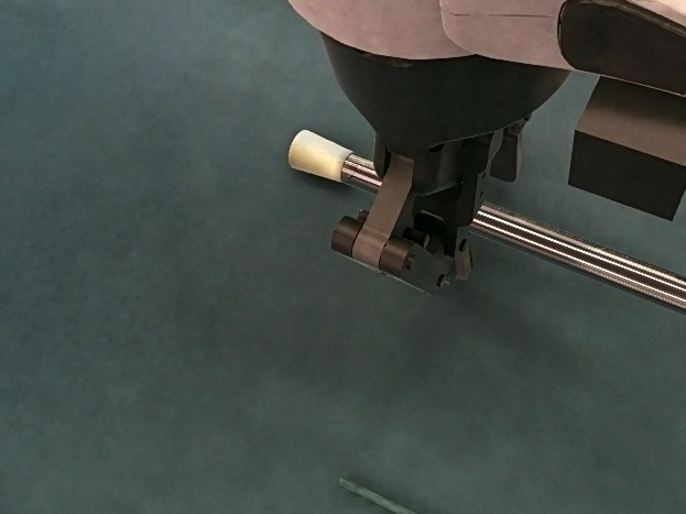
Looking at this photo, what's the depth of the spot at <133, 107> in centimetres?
approx. 44.2 cm
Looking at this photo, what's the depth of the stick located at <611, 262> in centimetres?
approx. 34.1 cm
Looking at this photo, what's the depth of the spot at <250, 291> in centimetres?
approx. 38.7 cm
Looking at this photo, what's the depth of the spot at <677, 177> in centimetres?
approx. 17.4 cm
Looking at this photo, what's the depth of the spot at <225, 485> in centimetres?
approx. 35.3 cm
